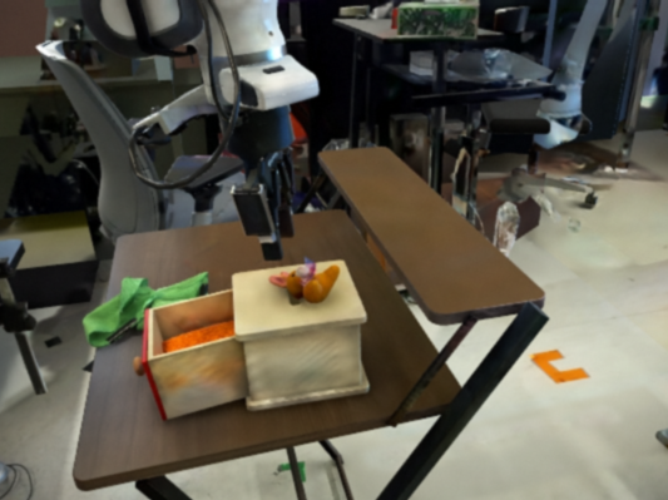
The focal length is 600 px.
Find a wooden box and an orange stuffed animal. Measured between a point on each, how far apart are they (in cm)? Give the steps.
Wooden box: at (257, 360), depth ≈ 69.6 cm
Orange stuffed animal: at (296, 286), depth ≈ 72.4 cm
Difference in the image plane ≈ 9.3 cm
Depth difference = 72.4 - 69.6 = 2.8 cm
Straight-line distance = sqrt(difference in the image plane^2 + depth difference^2) = sqrt(9.3^2 + 2.8^2) = 9.7 cm
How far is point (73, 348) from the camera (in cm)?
200.0
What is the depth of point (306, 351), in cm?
70.6
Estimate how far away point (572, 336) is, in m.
2.05
